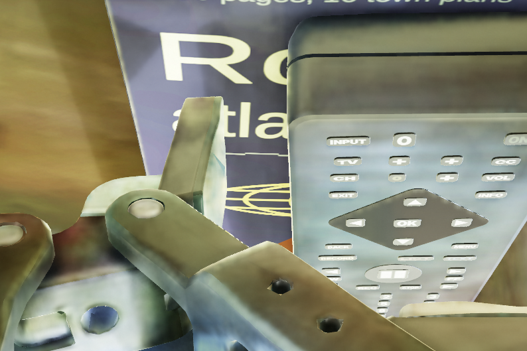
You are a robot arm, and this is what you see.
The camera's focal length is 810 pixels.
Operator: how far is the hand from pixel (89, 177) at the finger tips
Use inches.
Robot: 6.5 in.
